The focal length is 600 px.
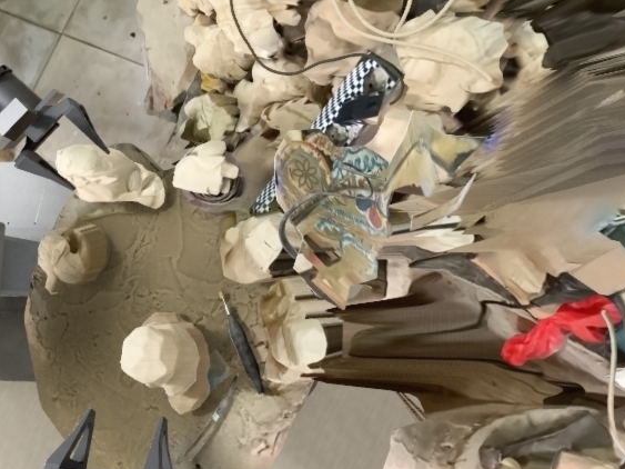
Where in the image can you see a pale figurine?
(184, 349)

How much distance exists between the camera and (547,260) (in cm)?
86.7

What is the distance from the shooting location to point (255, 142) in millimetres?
944

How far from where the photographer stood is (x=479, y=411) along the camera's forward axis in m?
1.003

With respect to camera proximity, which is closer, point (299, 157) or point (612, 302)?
point (299, 157)

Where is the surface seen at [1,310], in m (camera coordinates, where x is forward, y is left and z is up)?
(1.340, 0.705, -0.172)

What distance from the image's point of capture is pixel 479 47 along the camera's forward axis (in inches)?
32.41

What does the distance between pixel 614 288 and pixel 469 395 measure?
388 mm

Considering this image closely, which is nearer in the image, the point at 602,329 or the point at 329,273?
the point at 329,273

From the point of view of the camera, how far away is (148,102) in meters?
1.138

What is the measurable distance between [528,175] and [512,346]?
1.050 ft

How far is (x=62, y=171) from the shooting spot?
0.783 meters

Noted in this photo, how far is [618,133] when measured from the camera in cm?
70.2

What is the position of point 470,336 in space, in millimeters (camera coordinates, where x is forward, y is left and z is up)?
(1026, -269, -173)

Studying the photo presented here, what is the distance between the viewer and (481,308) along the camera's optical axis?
107.7 centimetres

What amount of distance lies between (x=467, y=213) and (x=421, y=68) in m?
0.232

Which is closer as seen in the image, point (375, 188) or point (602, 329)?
point (375, 188)

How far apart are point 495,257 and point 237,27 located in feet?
1.703
